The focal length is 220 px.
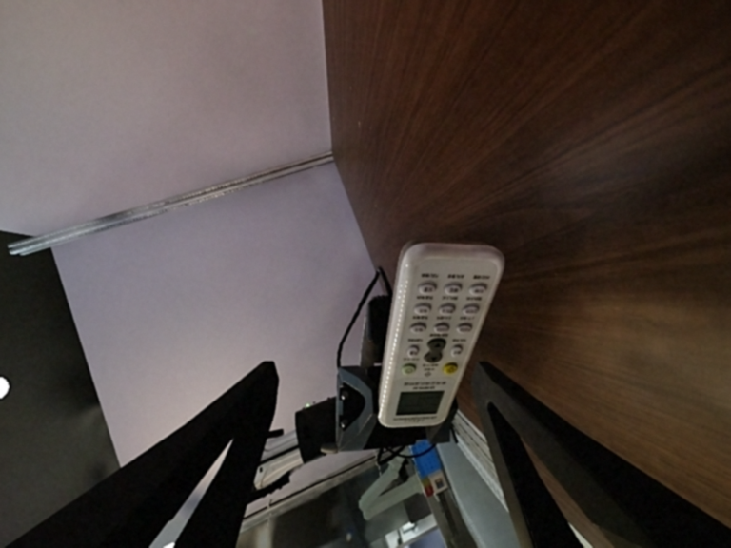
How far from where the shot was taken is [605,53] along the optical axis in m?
0.083

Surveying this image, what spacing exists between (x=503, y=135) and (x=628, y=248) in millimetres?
88

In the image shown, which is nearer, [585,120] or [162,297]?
[585,120]

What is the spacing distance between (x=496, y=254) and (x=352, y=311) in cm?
70.4

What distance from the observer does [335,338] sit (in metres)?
0.769

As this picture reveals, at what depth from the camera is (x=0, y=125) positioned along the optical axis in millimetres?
384

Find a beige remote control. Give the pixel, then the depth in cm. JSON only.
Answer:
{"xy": [431, 359], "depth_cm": 12.3}

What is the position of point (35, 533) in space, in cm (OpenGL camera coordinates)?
(-5.7, -4.5, -3.8)

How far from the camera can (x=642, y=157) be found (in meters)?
0.084

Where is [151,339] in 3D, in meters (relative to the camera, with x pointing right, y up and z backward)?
(-0.684, -0.209, -0.710)

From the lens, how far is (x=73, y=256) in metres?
0.705

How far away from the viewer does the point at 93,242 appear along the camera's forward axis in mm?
713

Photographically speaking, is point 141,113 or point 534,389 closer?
point 534,389

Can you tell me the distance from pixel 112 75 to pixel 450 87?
56.7cm

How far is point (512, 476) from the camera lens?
0.073m

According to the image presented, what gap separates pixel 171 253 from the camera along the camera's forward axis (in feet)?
2.410

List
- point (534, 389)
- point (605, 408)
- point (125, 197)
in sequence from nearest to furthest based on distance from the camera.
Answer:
point (605, 408) → point (534, 389) → point (125, 197)

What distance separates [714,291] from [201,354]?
0.954 m
